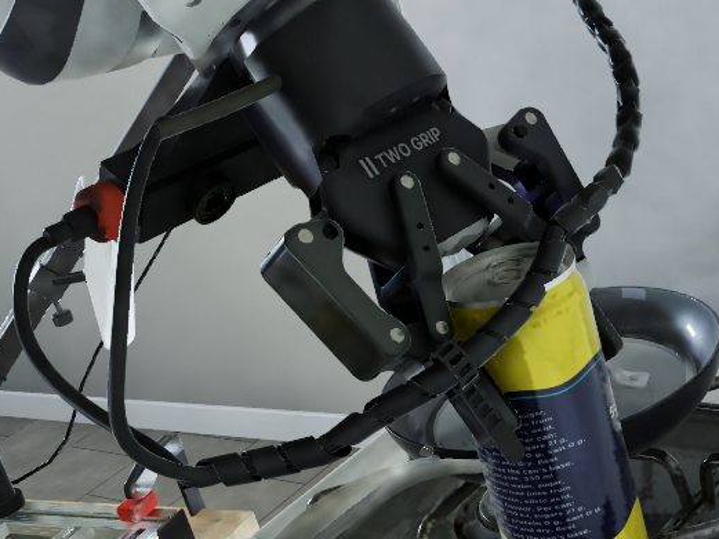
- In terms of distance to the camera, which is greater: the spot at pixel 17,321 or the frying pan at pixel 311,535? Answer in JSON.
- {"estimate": "frying pan at pixel 311,535"}
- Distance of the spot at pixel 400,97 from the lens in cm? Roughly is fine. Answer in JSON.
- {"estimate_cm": 47}
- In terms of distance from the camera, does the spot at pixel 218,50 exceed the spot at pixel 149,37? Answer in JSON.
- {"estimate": false}
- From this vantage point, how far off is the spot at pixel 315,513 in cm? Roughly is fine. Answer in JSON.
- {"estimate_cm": 60}
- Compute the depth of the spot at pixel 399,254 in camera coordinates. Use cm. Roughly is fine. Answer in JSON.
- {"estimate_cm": 48}
